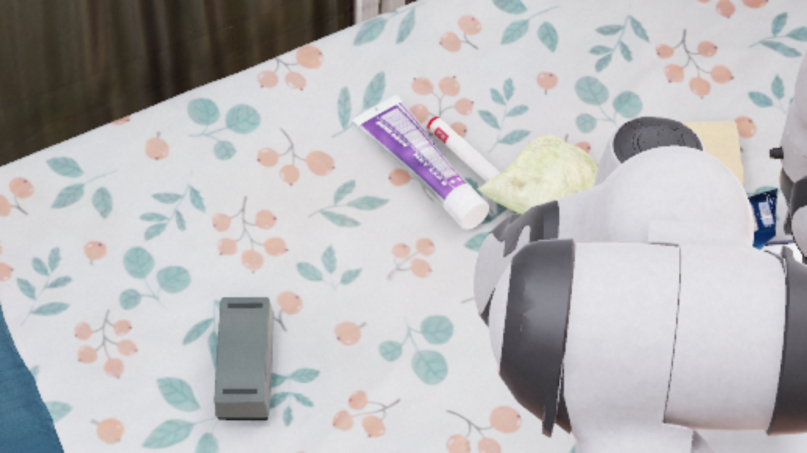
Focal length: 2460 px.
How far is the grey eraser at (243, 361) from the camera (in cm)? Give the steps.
True size ≈ 11.4 cm
Endpoints: (240, 419), (247, 297)
Apparent size = √((247 - 240)² + (419 - 297)²) = 122 px
Depth = focal length · true size / apparent size = 2460 · 11.4 / 122 = 229.9 cm
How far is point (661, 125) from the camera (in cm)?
190.7
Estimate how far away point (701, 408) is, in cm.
147.1
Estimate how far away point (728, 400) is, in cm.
146.5
